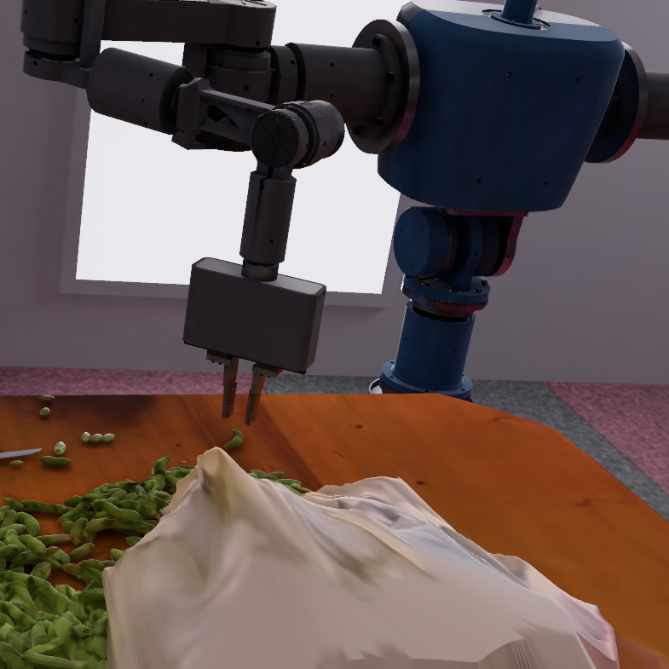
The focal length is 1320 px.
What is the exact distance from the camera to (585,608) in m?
1.16

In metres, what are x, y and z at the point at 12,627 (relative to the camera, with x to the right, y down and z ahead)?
(-0.239, 0.217, 0.955)

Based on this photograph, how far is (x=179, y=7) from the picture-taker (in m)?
1.49

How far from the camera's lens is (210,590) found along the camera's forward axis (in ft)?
2.93

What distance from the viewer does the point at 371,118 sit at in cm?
167.6

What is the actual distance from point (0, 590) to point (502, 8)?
3.611ft

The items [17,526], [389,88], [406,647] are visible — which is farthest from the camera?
[389,88]

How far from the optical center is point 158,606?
89.5 centimetres

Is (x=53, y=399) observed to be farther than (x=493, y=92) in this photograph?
No

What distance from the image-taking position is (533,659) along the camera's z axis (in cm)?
88.1

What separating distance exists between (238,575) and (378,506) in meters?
0.26

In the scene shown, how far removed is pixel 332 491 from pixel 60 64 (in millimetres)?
571

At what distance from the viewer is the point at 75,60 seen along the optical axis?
1435mm

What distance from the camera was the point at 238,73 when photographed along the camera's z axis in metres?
1.55

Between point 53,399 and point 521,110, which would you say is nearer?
point 53,399

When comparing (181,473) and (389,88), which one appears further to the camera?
(389,88)

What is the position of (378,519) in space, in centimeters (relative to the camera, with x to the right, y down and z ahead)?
(3.8, 15.6, 110.8)

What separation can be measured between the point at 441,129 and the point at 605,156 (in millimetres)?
295

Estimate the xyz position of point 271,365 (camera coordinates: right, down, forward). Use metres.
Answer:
(-0.065, 0.032, 1.353)

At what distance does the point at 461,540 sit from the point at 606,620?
14.6 centimetres

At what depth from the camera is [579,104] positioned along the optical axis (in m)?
1.75

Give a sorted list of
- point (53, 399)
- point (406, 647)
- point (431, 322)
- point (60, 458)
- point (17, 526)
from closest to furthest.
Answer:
1. point (406, 647)
2. point (17, 526)
3. point (60, 458)
4. point (53, 399)
5. point (431, 322)

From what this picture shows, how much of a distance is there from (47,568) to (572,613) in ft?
1.49
